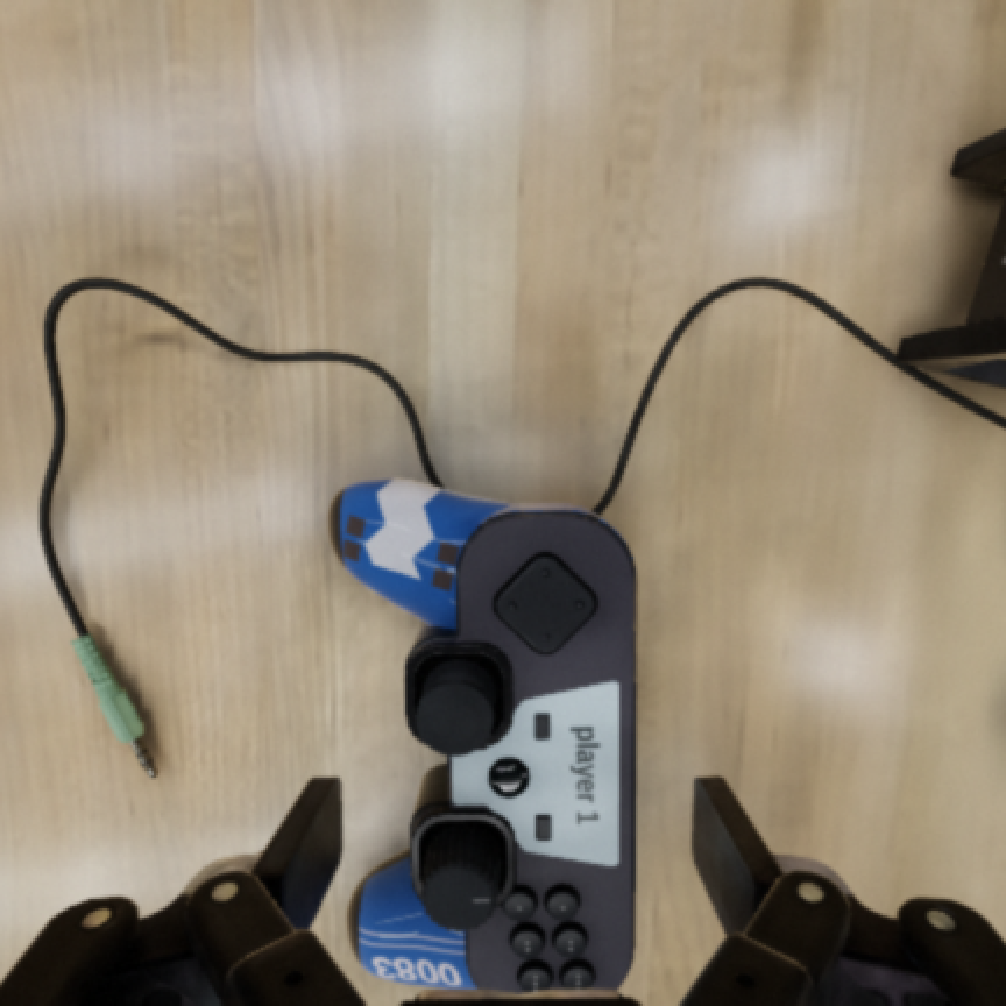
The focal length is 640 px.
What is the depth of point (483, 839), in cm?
16.5
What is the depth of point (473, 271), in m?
0.19
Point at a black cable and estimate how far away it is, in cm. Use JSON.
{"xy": [343, 357], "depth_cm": 19.3}
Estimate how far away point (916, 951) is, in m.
0.10
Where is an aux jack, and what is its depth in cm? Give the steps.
Location: (119, 699)
Edges: (79, 638), (155, 777)
Size in pixels = √((155 − 79)² + (777 − 638)²) = 158 px
True size ≈ 5.1 cm
Distance from the camera = focal length × true size ÷ size in pixels = 640 × 5.1 ÷ 158 = 20.7 cm
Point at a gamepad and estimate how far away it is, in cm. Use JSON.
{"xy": [518, 737], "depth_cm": 16.6}
